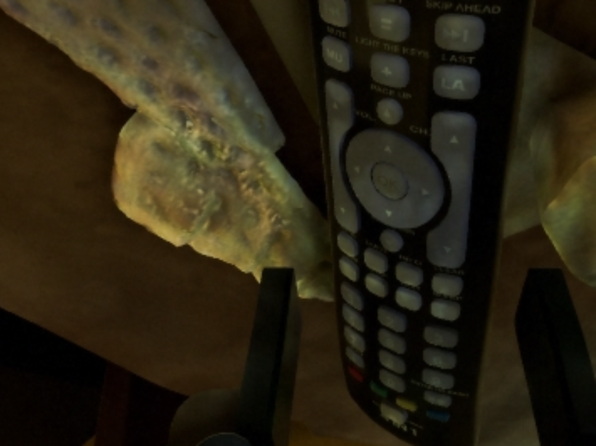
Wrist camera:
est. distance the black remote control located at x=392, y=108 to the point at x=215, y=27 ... 2 in
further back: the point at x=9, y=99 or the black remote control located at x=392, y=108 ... The point at x=9, y=99
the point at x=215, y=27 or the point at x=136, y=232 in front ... The point at x=215, y=27
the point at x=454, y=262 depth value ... 5 in
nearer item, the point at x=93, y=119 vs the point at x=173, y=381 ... The point at x=93, y=119
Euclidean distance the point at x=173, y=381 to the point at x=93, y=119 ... 5 in
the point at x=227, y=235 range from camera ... 7 in
